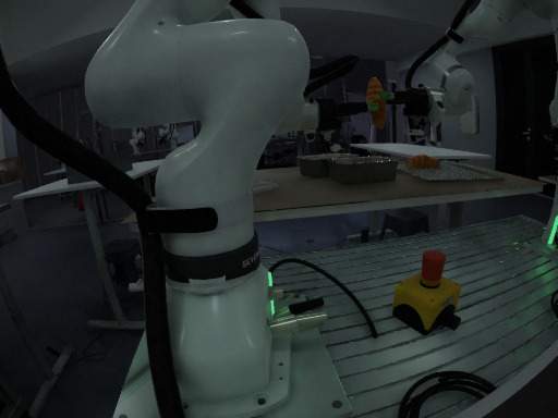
- Estimate the true distance between the brown bread near (372,96) and the emergency stop button near (433,298). Use a full sentence.
- The distance separating the brown bread near (372,96) and the emergency stop button near (433,298) is roughly 59 centimetres.
- Looking at this photo, what's the depth of the emergency stop button near (433,298)? Use a full sentence.
- The range from the camera to the emergency stop button near (433,298) is 33 centimetres.
- Which is closer to the camera if you compare the brown bread near (372,96) and the stool near (402,218)? Use a full sentence.
- When the brown bread near (372,96) and the stool near (402,218) are compared by distance to the camera, the closer is the brown bread.
- Please tell me the depth of the black cable near (372,330) as seen from the camera. Use a full sentence.
- The camera's distance to the black cable near (372,330) comes out to 35 centimetres.
- Which is closest to the camera between the clear container lid near (263,186) and the silver perforated tray near (448,173)? Use a full sentence.
- Of the clear container lid near (263,186) and the silver perforated tray near (448,173), the one in front from the camera's view is the clear container lid.
